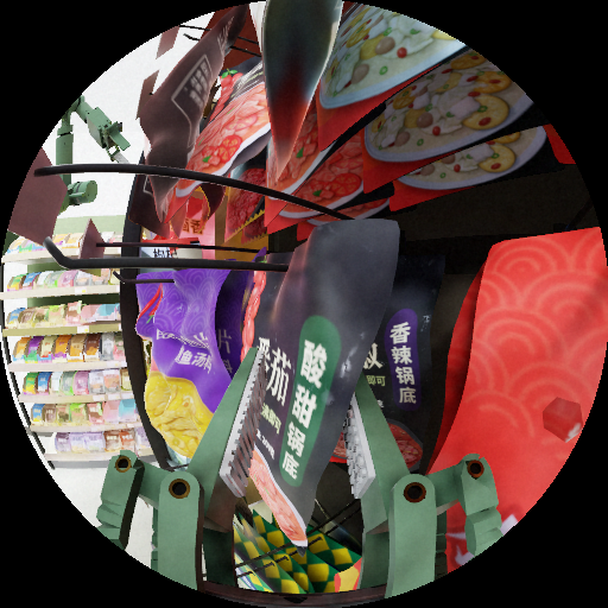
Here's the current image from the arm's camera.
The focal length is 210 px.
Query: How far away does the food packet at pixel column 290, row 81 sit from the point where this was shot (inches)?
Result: 2.0 inches
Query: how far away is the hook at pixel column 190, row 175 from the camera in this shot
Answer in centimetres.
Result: 8.3 centimetres
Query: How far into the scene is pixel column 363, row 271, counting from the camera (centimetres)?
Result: 6.6 centimetres
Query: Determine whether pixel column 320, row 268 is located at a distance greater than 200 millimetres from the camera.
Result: no
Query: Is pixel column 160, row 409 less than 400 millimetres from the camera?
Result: yes
